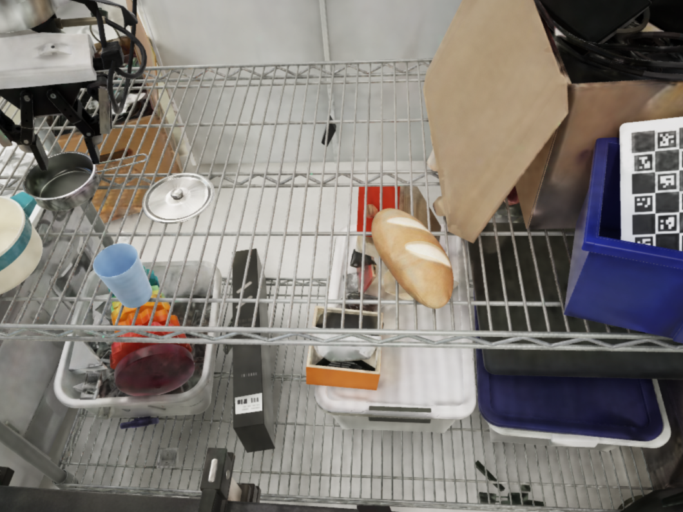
Prompt: What's the depth of the brown bread loaf at pixel (429,272) in this frame? Roughly is fine.
Response: The camera is 23 inches from the brown bread loaf at pixel (429,272).

Prompt: Guess how far the spot at pixel (213,256) is from the lens. Roughly is fine.
Response: 65 inches, roughly.

Prompt: How much farther from the viewer is the spot at pixel (328,400) than the spot at pixel (35,96)? Roughly is fine.
Response: Roughly 16 inches.

Prompt: How far does the spot at pixel (199,493) lie from the point of view of this shot? Roughly is fine.
Response: That's 43 inches.

Prompt: I'm trying to tell which is farther from the camera, the spot at pixel (341,180) or the spot at pixel (93,279).
Response: The more distant is the spot at pixel (341,180).

